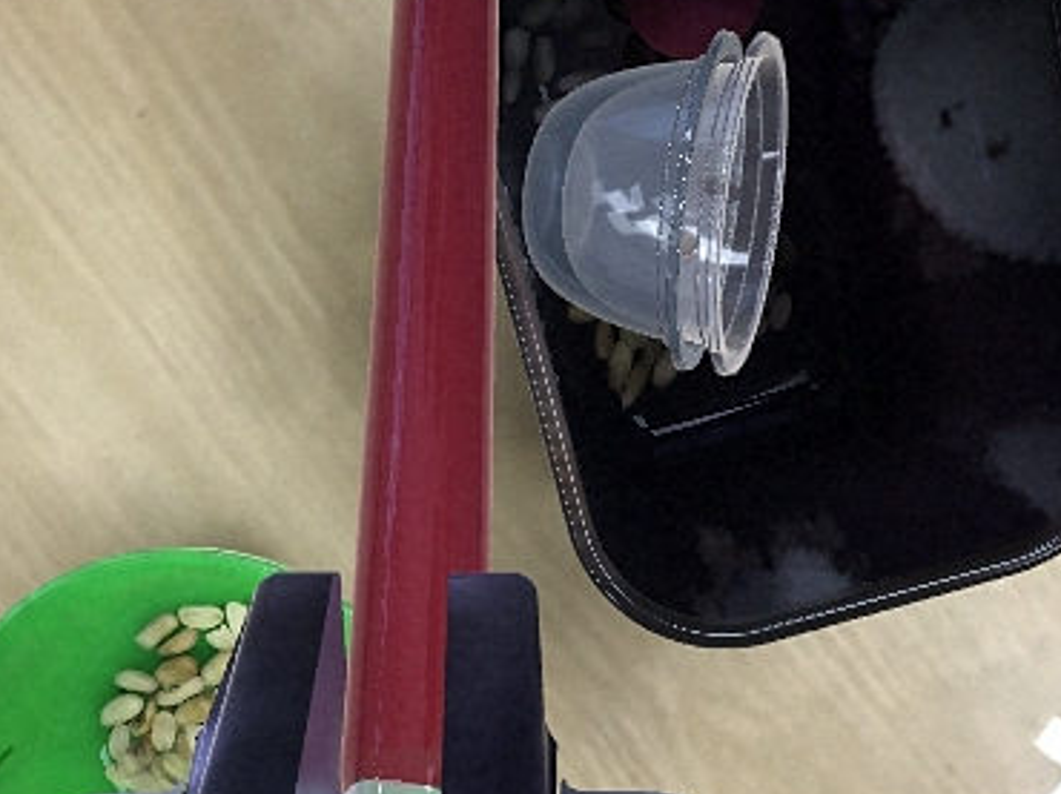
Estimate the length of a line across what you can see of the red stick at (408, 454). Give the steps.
True span: about 1.2 cm
Endpoints: (361, 451), (492, 460)
Span in the image = sqrt((492 - 361)^2 + (460 - 451)^2) = 131 px
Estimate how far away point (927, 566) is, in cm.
28.4
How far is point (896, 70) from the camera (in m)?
0.34
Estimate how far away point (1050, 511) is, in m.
0.28
